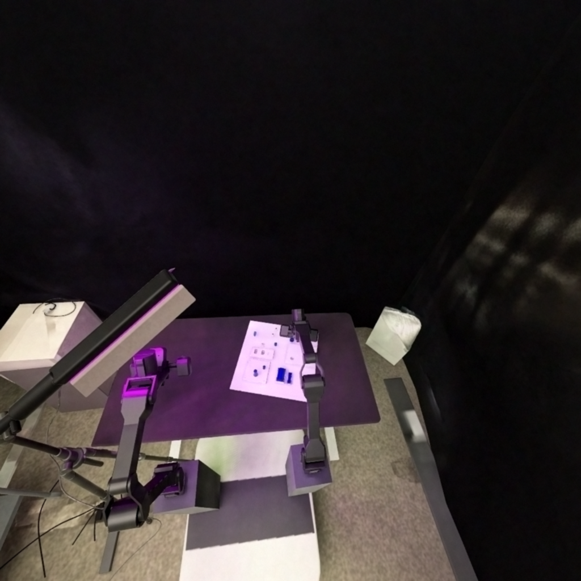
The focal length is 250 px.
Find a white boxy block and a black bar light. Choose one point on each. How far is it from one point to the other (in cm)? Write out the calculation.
White boxy block: at (399, 339), depth ≈ 203.9 cm
Black bar light: at (110, 348), depth ≈ 62.1 cm
Difference in the image plane ≈ 135.2 cm
Depth difference = 203.9 - 62.1 = 141.8 cm
Total distance = √(difference in the image plane² + depth difference²) = √(135.2² + 141.8²) = 195.9 cm
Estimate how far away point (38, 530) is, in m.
1.413
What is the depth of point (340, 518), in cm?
152.1
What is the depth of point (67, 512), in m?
1.473
